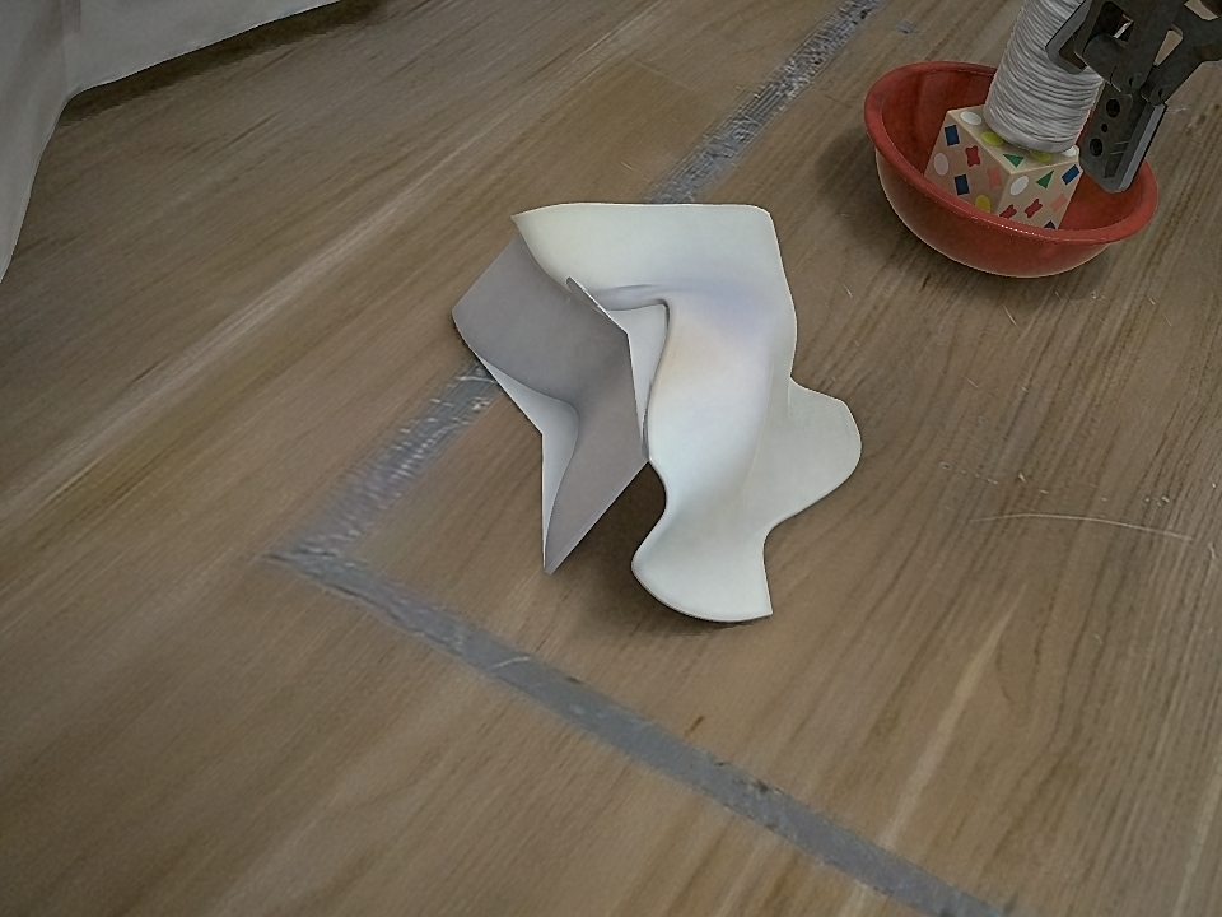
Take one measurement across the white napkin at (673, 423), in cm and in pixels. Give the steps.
Physical span ≈ 19.1 cm
Opposite edges: (593, 202), (745, 621)
Span in pixels = √((745 − 593)² + (621 − 202)²) = 446 px
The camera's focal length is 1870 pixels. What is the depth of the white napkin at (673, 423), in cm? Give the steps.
Depth = focal length × physical span ÷ span in pixels = 1870 × 19.1 ÷ 446 = 80.1 cm
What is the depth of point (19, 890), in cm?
57.9
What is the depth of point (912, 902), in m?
0.672
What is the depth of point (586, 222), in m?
0.787
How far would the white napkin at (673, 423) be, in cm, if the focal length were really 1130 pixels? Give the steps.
Depth = focal length × physical span ÷ span in pixels = 1130 × 19.1 ÷ 446 = 48.4 cm
